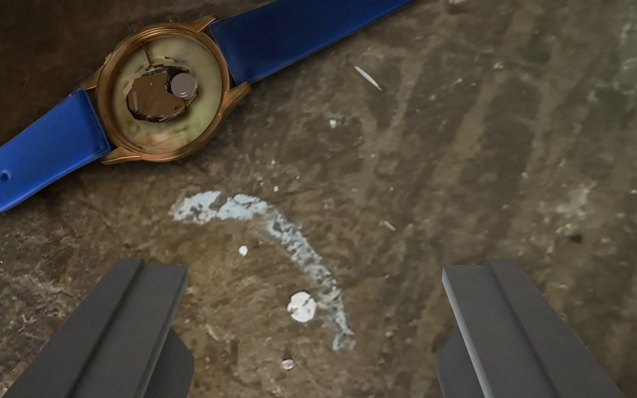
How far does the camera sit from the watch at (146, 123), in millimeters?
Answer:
195 millimeters
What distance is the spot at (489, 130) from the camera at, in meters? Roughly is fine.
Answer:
0.18 meters
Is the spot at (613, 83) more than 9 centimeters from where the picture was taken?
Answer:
Yes
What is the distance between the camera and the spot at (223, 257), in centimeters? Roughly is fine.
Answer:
19 centimeters
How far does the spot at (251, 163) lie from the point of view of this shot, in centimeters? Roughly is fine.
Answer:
19 centimeters
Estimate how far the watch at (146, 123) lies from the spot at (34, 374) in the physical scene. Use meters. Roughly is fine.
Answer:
0.12 meters
